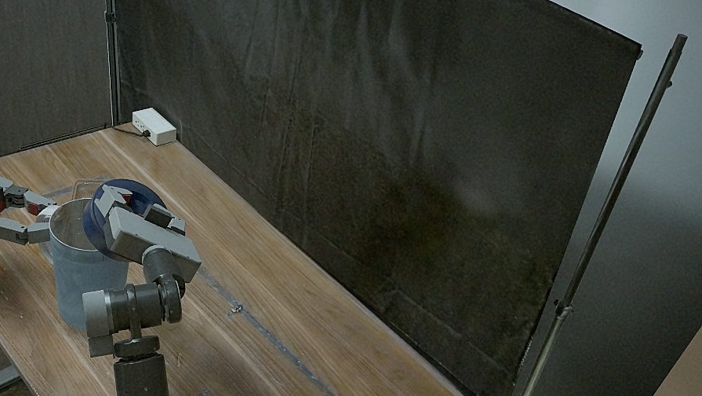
The spot at pixel (256,353) sits 1.62 metres from the camera.
The spot at pixel (471,382) sits 1.65 metres from the camera.
The white power outlet box at (144,117) sits 2.20 metres from the camera.
The spot at pixel (347,20) sits 1.55 metres from the camera.
The spot at pixel (321,361) sits 1.63 metres from the camera.
